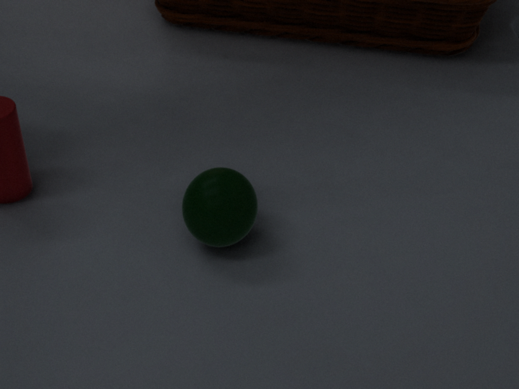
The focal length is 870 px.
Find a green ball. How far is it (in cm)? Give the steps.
Position in the image: (231, 211)
Edge pixels: (192, 179), (247, 234)
Apparent size = sqrt((247 - 192)**2 + (234 - 179)**2) = 78 px
Real size ~ 4.2 cm
Depth = focal length * real size / apparent size = 870 * 4.2 / 78 = 46.8 cm
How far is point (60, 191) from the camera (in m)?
0.52
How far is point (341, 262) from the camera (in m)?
0.47
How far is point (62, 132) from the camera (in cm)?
57.3
